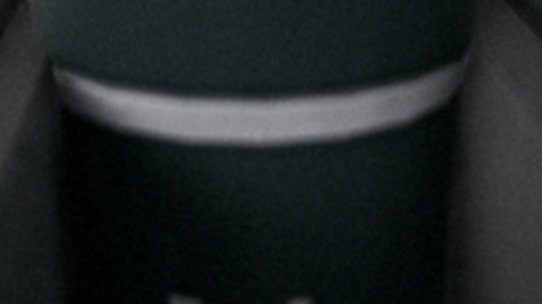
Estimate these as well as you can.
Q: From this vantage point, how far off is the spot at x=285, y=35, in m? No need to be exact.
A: I'd say 0.05 m.
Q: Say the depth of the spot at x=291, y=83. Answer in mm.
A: Its depth is about 46 mm.
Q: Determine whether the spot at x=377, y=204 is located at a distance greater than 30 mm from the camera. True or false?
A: true
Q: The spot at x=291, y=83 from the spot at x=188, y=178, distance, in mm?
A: roughly 7 mm
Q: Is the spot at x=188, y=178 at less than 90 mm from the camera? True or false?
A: true
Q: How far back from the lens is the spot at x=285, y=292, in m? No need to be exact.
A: Estimated at 0.05 m.
